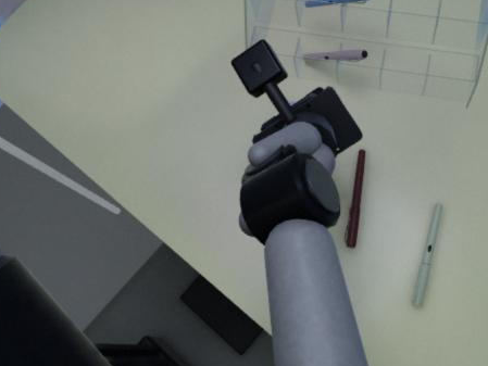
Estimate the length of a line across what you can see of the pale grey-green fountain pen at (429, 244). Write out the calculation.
Physical span ≈ 14.1 cm
Opposite edges: (416, 306), (439, 203)
Apparent span = √((439 − 416)² + (306 − 203)²) = 106 px
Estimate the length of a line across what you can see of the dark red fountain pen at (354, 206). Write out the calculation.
Physical span ≈ 13.9 cm
Opposite edges: (349, 247), (362, 150)
Apparent span = √((362 − 349)² + (247 − 150)²) = 98 px
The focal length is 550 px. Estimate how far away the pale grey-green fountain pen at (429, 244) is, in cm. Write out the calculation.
Distance from the camera = focal length × physical span ÷ apparent span = 550 × 14.1 ÷ 106 = 73.2 cm
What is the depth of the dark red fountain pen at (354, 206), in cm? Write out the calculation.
Distance from the camera = focal length × physical span ÷ apparent span = 550 × 13.9 ÷ 98 = 78.0 cm
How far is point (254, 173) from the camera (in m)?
0.469
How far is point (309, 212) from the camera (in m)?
0.399
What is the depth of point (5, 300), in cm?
16.7
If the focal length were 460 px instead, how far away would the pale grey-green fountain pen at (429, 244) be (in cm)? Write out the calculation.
Distance from the camera = focal length × physical span ÷ apparent span = 460 × 14.1 ÷ 106 = 61.2 cm
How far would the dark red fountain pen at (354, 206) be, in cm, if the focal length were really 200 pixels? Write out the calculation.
Distance from the camera = focal length × physical span ÷ apparent span = 200 × 13.9 ÷ 98 = 28.4 cm
